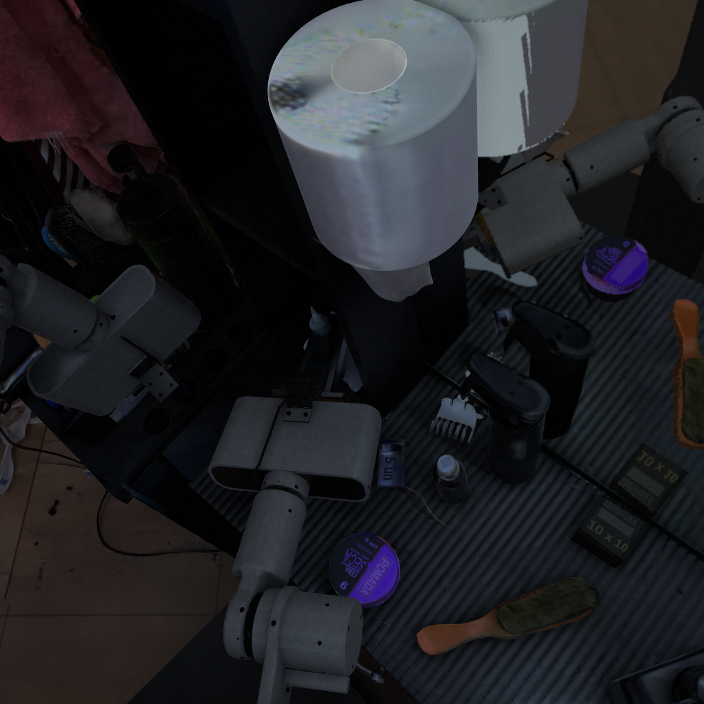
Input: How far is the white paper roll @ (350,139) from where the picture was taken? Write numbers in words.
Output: Thirteen inches
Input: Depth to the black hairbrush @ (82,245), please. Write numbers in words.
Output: Forty inches
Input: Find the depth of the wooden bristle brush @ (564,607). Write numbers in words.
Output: Twenty-six inches
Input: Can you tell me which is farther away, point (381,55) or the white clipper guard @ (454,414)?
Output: The white clipper guard @ (454,414)
